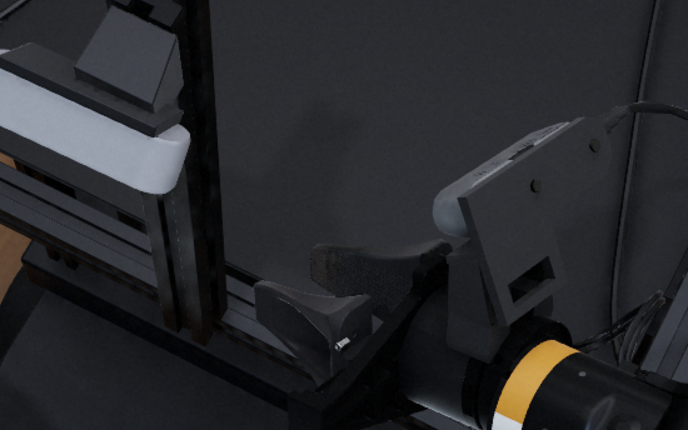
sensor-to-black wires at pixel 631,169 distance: 45.0 inches
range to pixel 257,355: 64.7 inches
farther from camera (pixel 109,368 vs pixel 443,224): Pixel 109,368
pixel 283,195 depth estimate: 44.8 inches
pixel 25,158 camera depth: 45.1 inches
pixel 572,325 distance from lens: 43.6 inches
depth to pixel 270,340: 43.5 inches
